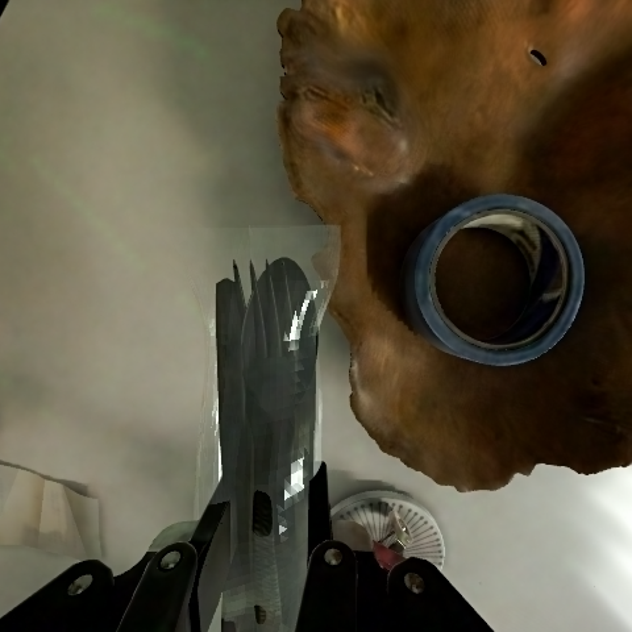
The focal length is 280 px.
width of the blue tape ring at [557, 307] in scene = 4 inches
